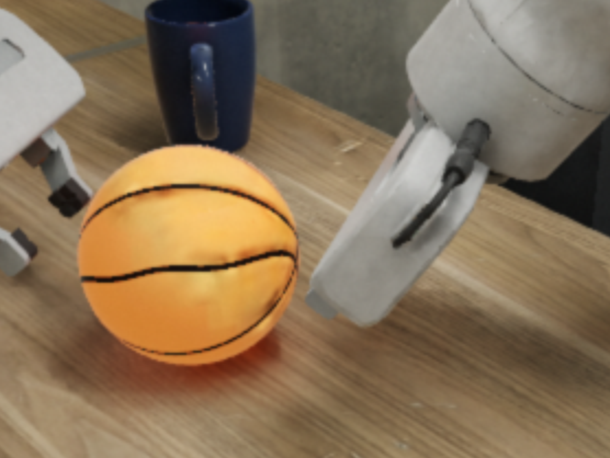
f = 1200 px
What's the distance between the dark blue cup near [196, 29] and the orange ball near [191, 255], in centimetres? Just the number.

29.8

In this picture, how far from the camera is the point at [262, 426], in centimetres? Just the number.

62.1

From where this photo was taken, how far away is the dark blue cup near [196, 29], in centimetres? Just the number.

85.7

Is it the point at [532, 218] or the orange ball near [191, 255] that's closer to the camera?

orange ball near [191, 255]

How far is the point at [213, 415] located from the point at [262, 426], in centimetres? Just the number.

2.8

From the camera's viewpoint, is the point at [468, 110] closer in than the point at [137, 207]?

Yes

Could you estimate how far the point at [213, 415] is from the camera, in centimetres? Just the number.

63.1

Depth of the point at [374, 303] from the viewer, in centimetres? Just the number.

51.5

